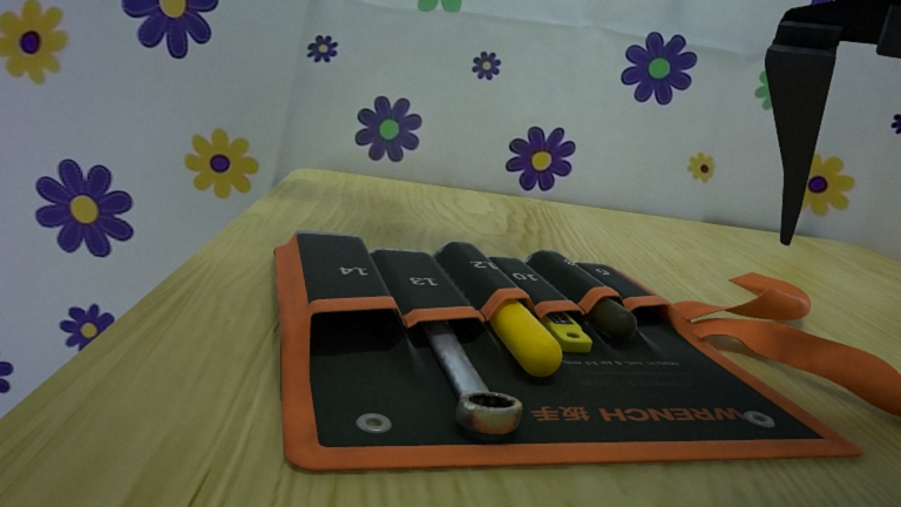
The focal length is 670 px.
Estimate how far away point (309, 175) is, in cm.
62.8
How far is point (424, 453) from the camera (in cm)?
19.9
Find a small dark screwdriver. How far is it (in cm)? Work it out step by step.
Position in the image: (603, 319)
Opposite edges: (592, 306), (634, 334)
Size in pixels = sqrt((634 - 592)^2 + (334 - 306)^2) = 50 px
Actual size ≈ 2.5 cm
Depth = focal length * actual size / size in pixels = 670 * 2.5 / 50 = 33.5 cm
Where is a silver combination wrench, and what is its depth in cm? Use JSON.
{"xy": [463, 380], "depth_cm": 24.0}
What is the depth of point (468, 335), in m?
0.296
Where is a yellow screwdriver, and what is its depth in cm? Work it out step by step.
Position in the image: (507, 317)
Opposite edges: (511, 352), (542, 324)
Size in pixels = sqrt((542 - 511)^2 + (352 - 324)^2) = 42 px
Actual size ≈ 1.6 cm
Depth = focal length * actual size / size in pixels = 670 * 1.6 / 42 = 25.5 cm
